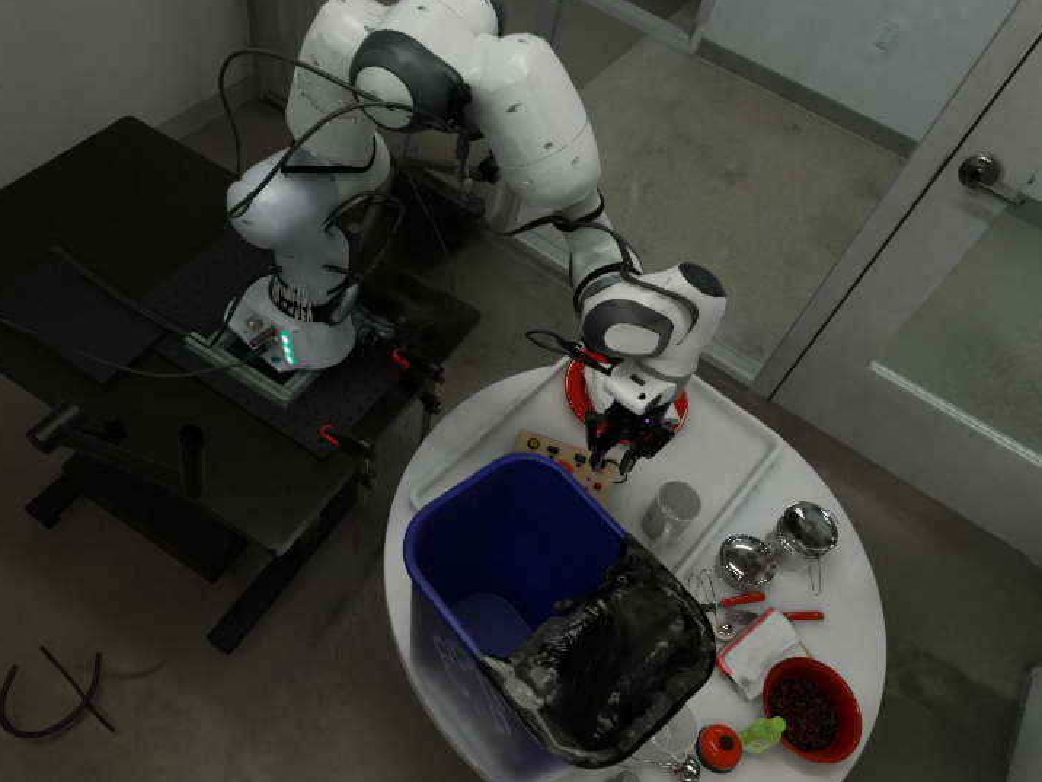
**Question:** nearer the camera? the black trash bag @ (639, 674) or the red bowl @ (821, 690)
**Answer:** The black trash bag, it seems.

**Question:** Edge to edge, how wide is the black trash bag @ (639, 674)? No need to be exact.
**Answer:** 19 cm or so.

